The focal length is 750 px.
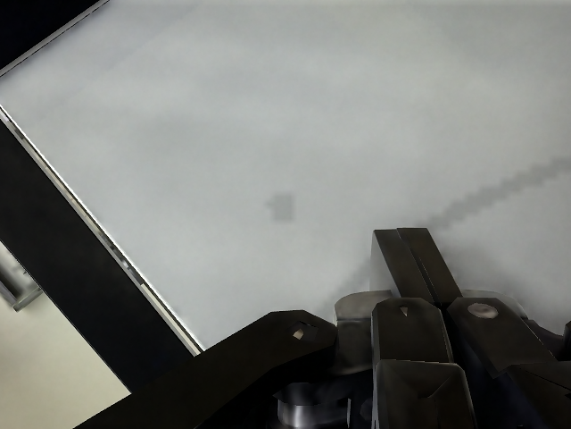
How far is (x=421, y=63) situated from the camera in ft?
0.786

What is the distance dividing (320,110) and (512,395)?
15.3 cm

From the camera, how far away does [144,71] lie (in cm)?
30.5

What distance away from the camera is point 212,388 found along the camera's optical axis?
0.106 meters

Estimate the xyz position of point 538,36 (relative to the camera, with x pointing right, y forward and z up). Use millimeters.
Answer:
(76, 227, 53)

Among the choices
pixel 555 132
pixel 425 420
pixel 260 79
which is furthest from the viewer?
pixel 260 79

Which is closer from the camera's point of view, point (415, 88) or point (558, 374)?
point (558, 374)

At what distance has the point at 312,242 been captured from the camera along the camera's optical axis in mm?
204

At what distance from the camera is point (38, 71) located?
342mm

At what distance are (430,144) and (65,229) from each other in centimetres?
21.4

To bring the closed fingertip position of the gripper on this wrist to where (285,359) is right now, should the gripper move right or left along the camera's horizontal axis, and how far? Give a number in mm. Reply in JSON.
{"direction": "left", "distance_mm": 25}

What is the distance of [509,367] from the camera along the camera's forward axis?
104 millimetres

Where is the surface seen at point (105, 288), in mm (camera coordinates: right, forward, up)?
(-90, 374, -37)

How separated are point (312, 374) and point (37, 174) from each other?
273mm

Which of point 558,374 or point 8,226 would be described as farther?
point 8,226

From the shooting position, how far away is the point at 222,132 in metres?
0.255

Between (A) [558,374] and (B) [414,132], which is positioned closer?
(A) [558,374]

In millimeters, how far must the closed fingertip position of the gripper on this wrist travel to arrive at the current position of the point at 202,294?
59

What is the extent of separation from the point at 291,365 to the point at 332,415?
0.016 m

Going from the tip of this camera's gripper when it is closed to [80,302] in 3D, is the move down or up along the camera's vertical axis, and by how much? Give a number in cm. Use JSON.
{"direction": "down", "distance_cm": 3.1}

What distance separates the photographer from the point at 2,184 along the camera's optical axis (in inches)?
13.91

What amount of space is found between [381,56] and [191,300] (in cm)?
10.5

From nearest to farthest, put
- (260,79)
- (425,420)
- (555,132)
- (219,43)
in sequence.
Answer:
(425,420)
(555,132)
(260,79)
(219,43)

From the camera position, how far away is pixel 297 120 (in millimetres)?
244

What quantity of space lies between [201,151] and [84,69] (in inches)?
4.09

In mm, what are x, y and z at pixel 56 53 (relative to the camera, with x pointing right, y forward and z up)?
(-106, 348, 75)

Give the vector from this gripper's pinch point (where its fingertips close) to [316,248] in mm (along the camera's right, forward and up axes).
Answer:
(-17, 29, 3)
